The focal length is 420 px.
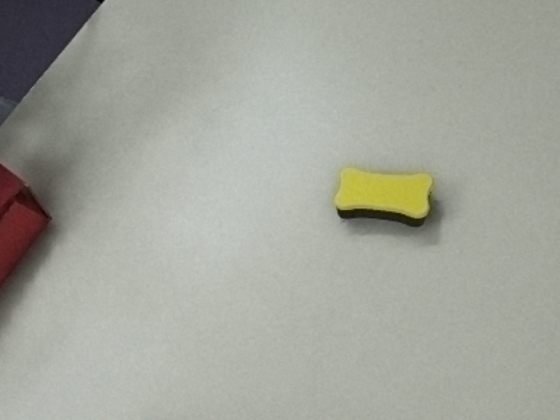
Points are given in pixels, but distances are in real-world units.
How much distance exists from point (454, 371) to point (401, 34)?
0.300 meters

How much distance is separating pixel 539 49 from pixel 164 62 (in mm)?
349

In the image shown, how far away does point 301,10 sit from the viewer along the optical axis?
465 mm

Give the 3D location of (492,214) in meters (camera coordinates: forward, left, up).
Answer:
(0.333, -0.157, -0.008)

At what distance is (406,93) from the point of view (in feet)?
1.299

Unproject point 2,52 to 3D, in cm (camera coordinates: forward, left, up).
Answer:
(185.7, 121.7, 66.5)

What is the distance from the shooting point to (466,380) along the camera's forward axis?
28.5 centimetres

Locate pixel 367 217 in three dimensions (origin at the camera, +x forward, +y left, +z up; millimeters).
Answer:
(351, -69, -10)

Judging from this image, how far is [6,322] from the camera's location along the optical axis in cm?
38.4

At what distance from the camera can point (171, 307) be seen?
35.4 centimetres

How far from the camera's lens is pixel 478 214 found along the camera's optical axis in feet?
1.100

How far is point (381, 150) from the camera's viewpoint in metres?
0.377

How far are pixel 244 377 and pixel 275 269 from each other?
93mm

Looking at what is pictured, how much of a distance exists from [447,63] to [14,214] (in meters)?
0.417

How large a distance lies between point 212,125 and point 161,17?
17.0cm

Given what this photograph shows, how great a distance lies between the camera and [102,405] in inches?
12.86

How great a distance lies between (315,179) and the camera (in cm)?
37.8

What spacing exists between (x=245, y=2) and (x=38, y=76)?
5.249 feet
